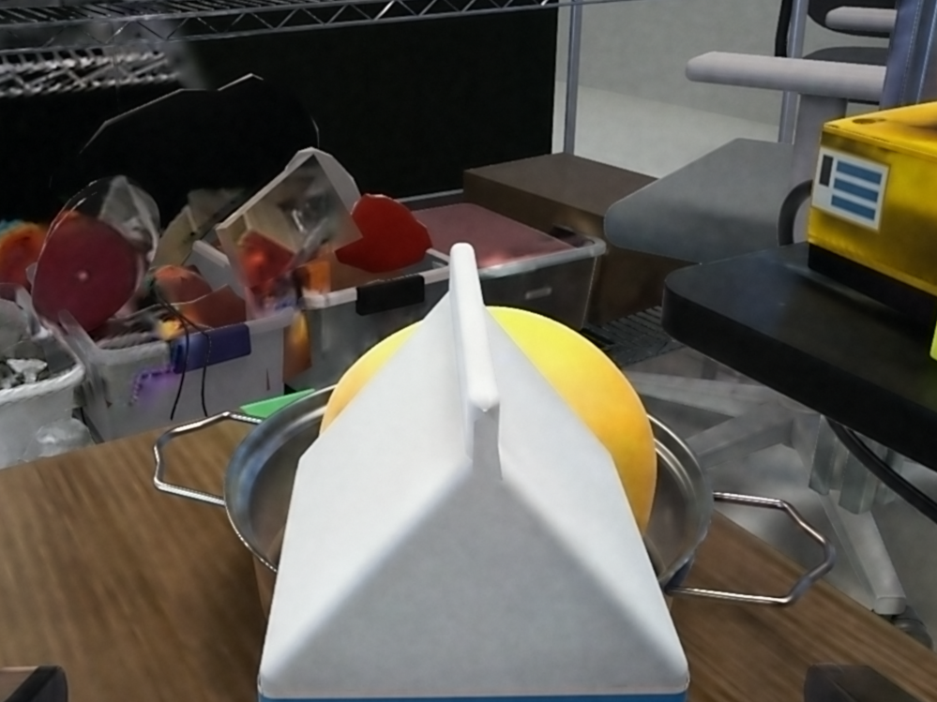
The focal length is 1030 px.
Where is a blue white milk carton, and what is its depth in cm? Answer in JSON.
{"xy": [428, 645], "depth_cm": 9.1}
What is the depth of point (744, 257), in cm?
37.3
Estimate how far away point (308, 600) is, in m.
0.094
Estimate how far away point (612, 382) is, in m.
0.193
